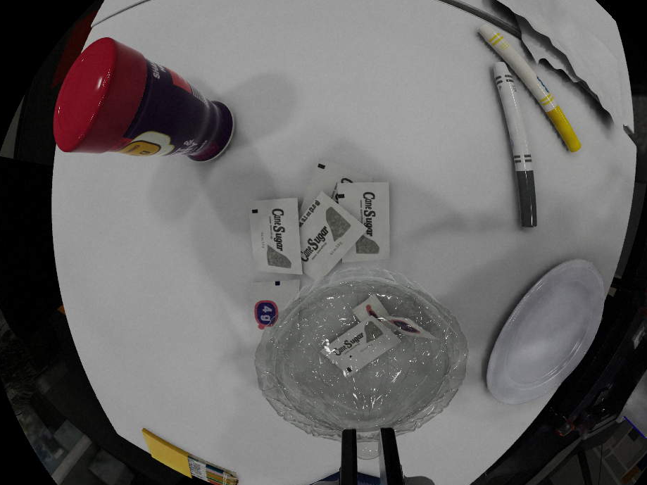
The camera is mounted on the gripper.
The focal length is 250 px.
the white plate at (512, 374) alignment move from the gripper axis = Right by 18.0 cm; down by 7.4 cm
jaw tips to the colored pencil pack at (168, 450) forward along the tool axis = 9.5 cm
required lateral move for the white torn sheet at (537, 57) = Right
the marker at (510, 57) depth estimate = 12.2 cm
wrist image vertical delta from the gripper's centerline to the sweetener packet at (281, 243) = Up by 7.3 cm
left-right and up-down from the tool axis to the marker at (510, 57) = Right by 12.5 cm; up by 23.6 cm
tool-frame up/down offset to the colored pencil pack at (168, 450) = Down by 27.8 cm
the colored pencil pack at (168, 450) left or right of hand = Left
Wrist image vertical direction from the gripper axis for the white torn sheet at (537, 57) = Up
